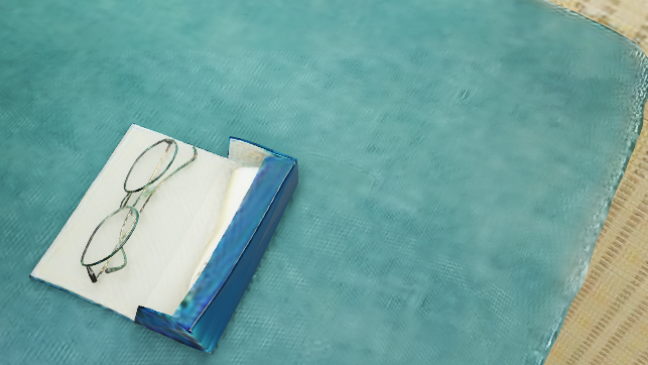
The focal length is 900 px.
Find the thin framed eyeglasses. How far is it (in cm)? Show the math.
Pixel: (156, 157)
Edge pixels: (89, 276), (176, 142)
Apparent size = √((176 − 89)² + (276 − 142)²) = 160 px
True size ≈ 12.3 cm
Distance = focal length × true size ÷ apparent size = 900 × 12.3 ÷ 160 = 69.2 cm
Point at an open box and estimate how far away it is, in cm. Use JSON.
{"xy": [149, 299], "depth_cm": 65.6}
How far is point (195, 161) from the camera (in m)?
0.735
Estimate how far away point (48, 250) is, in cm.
67.6
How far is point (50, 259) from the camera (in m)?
0.671
